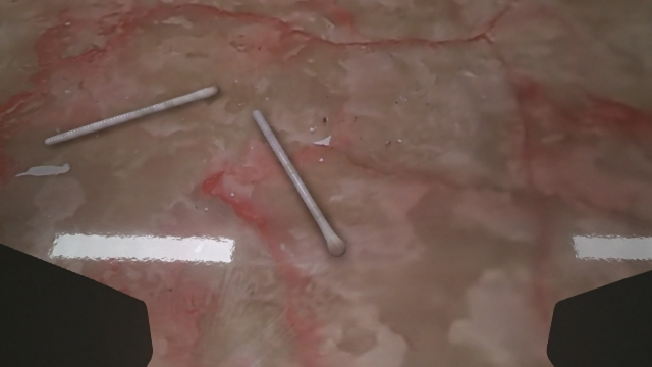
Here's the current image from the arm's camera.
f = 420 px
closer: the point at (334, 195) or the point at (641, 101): The point at (334, 195)
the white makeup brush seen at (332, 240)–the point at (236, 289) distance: 0.078 m
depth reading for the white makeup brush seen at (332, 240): 0.312 m
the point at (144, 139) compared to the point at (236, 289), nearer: The point at (236, 289)
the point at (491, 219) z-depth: 0.330 m
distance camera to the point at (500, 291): 0.301 m
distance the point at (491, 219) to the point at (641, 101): 0.208 m
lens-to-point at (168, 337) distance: 0.283 m
